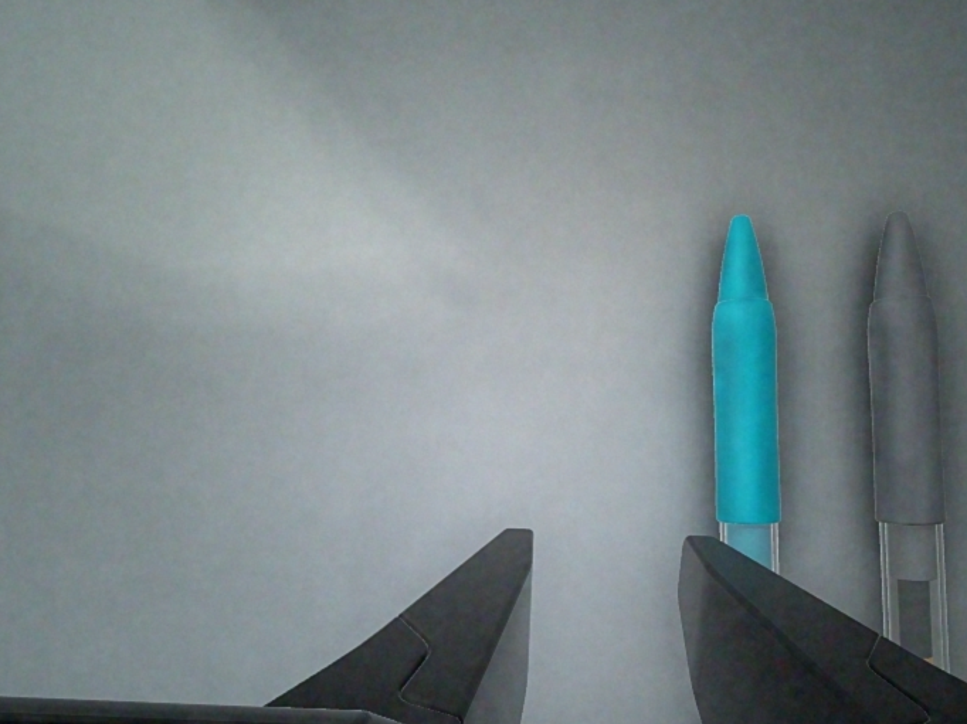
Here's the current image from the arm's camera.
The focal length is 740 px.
Input: Gripper needs to face the teal pen grip @ (740,264). What's the shift across and up/down, in mm? Answer in a sentence.
Output: To line the gripper up with the teal pen grip @ (740,264), it should move 27 millimetres to the right and 39 millimetres up.
Input: Horizontally speaking, is the grey pen grip @ (916,390) right of the tool tip?
Output: Yes
Input: How far are the gripper fingertips from the spot at (881,255), in mm? Answer in a sentence.
Output: From the fingertips, the distance to the spot at (881,255) comes to 81 millimetres.
Input: How far in front of the end effector tip, along its axis, is the teal pen grip @ (740,264), in mm? Answer in a sentence.
Output: In the pointing direction, the distance still to close between the jaws and the teal pen grip @ (740,264) is 44 millimetres.
Input: From the wrist camera, does the spot at (933,451) show up left or right of the gripper? Answer in a sentence.
Output: The spot at (933,451) lies to the gripper's right.
Input: you're the gripper. is the spot at (919,458) less than 100 millimetres from your fingertips?
Output: Yes
